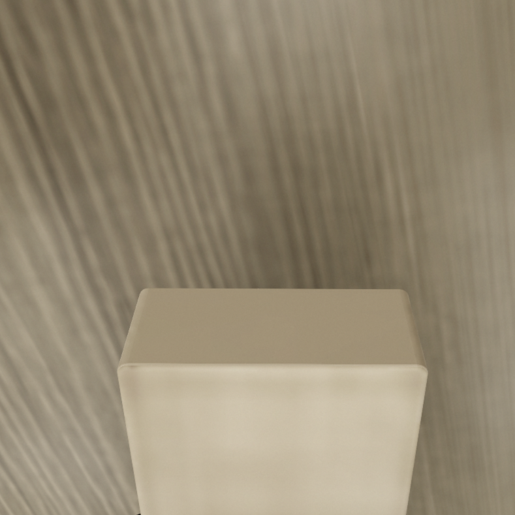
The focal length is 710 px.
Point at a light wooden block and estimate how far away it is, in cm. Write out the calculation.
Pixel: (312, 470)
Opposite edges: (137, 494), (409, 495)
Span in pixels = √((409 - 137)² + (495 - 494)²) = 272 px
Physical span ≈ 2.9 cm
Distance from the camera = focal length × physical span / span in pixels = 710 × 2.9 / 272 = 7.6 cm
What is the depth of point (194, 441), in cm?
7.2
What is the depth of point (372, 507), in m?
0.077
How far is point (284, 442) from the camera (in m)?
0.072
